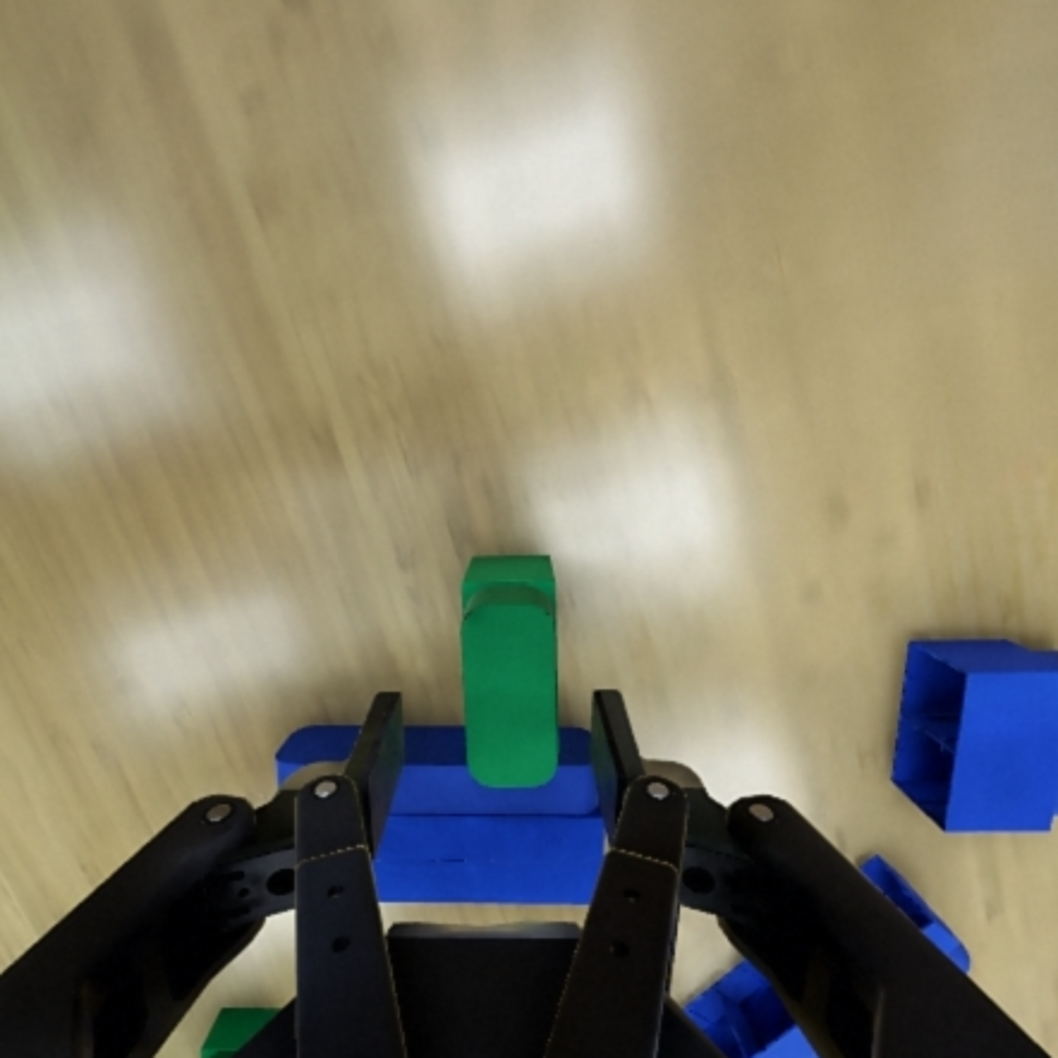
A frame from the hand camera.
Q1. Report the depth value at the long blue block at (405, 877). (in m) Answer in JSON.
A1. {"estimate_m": 0.214}

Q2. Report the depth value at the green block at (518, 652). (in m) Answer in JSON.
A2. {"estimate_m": 0.167}

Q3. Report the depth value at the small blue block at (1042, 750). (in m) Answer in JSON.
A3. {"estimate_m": 0.198}

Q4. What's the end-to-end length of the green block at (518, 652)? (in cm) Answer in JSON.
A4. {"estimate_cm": 7.8}

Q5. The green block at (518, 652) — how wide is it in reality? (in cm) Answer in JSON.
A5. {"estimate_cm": 2.8}

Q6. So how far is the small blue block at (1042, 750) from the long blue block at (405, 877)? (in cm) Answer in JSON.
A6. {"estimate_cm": 23.4}

